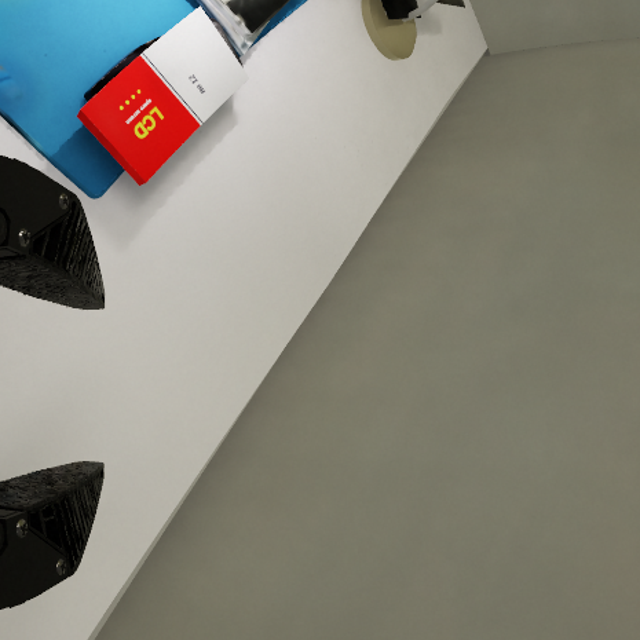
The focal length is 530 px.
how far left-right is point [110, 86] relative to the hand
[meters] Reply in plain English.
That's 0.083 metres to the left.

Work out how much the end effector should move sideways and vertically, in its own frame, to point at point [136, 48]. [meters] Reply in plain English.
You'd move 0.078 metres to the left and 0.300 metres up.

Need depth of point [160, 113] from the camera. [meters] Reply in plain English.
The depth is 0.407 metres.

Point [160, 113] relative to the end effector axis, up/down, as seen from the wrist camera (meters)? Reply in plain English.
Offset is 0.233 metres up.

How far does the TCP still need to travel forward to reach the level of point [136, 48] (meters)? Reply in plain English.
0.191 metres forward.

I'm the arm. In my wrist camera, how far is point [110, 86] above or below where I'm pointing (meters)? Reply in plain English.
Target offset 0.241 metres up.

